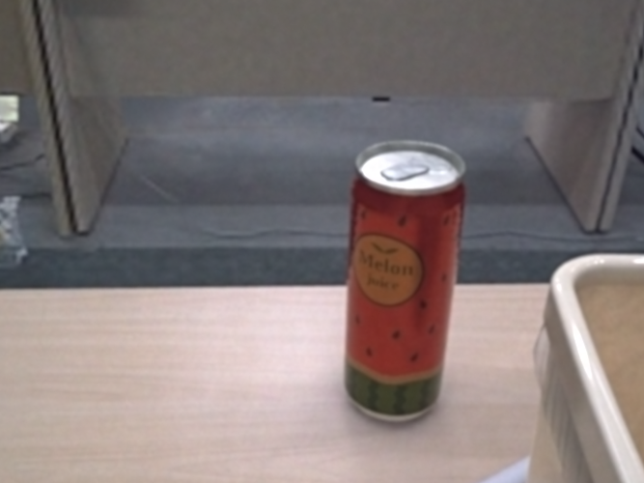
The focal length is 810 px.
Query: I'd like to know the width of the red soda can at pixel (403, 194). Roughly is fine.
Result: 0.05 meters
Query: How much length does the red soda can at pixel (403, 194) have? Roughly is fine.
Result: 0.15 meters
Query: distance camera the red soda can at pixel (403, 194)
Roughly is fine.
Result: 0.37 meters
